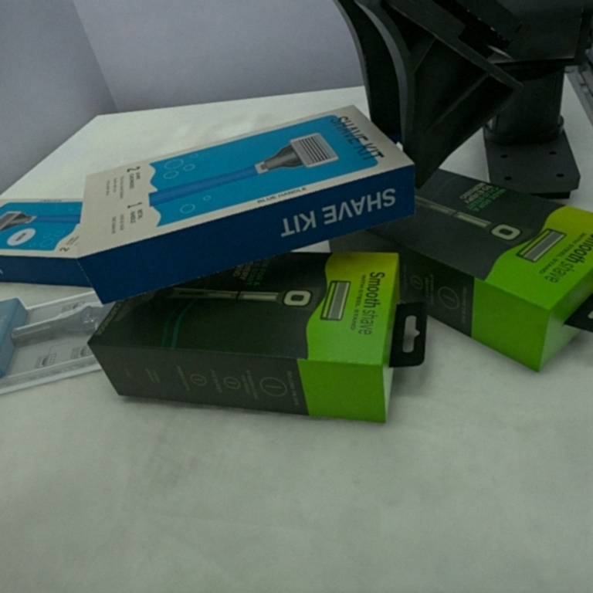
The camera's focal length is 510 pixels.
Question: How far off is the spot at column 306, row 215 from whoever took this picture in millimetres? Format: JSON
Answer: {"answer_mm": 285}

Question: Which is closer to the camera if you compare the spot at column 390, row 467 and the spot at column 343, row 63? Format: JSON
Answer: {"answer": "spot at column 390, row 467"}

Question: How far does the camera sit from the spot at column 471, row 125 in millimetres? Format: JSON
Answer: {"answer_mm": 293}

